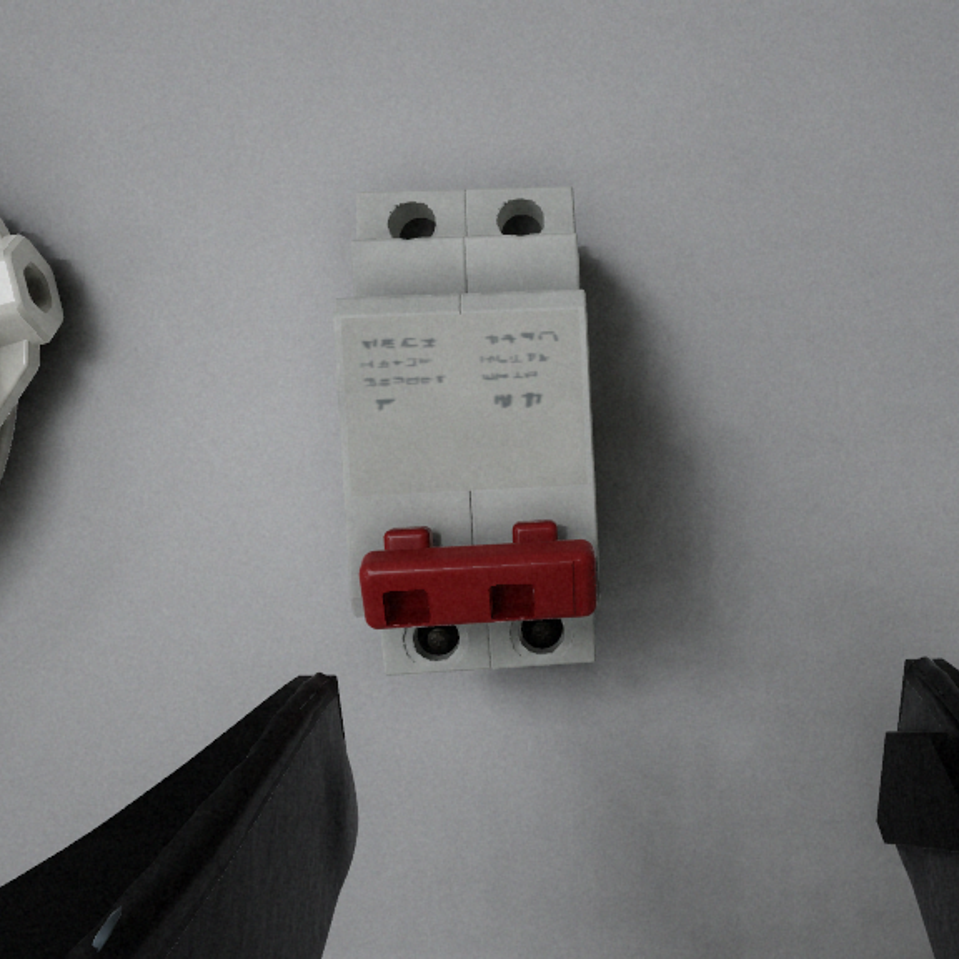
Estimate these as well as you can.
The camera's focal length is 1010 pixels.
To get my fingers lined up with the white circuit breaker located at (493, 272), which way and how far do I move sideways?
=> Probably 1.9 cm to the left.
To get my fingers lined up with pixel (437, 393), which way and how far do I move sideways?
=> Probably 2.5 cm to the left.
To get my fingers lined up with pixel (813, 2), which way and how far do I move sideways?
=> Probably 3.9 cm to the right.
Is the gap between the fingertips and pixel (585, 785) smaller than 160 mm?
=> yes
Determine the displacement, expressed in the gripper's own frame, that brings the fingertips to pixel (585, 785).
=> The gripper should go 0.7 cm to the left, 6.2 cm down and 7.0 cm forward.
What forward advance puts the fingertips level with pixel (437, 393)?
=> 3.2 cm from the fingertips.
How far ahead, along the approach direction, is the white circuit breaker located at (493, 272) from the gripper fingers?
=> About 5.5 cm.
